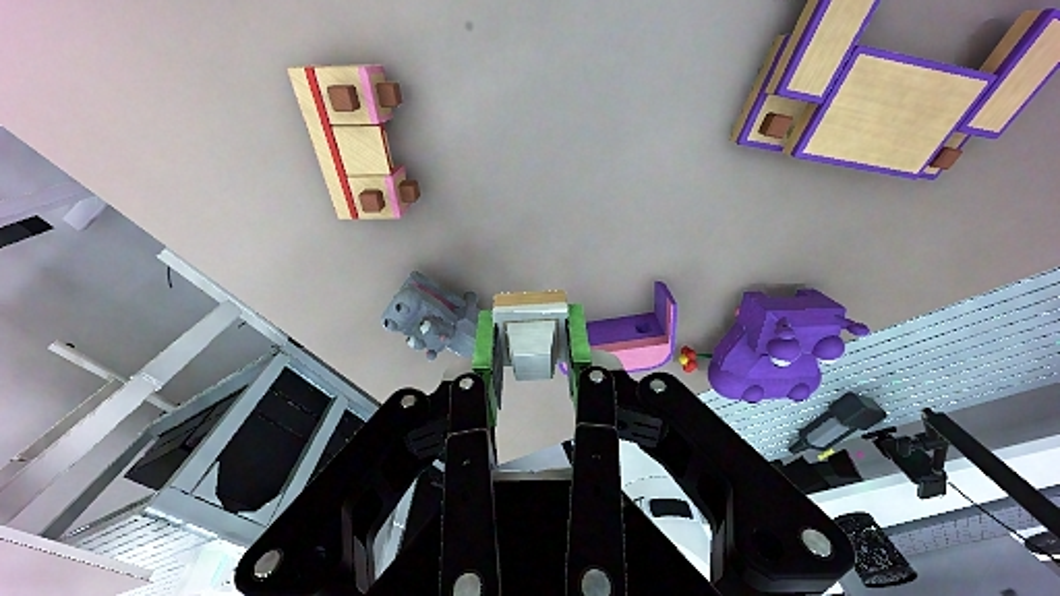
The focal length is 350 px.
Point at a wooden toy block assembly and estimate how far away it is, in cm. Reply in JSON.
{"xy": [371, 104], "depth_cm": 21.9}
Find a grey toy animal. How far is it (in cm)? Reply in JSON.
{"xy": [427, 309], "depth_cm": 28.1}
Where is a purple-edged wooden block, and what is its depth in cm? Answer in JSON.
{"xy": [814, 58], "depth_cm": 20.6}
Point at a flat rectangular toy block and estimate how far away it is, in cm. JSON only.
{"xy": [870, 131], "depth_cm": 22.9}
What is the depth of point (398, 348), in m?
0.382
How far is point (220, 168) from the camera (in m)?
0.272
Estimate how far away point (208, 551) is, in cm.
100.2
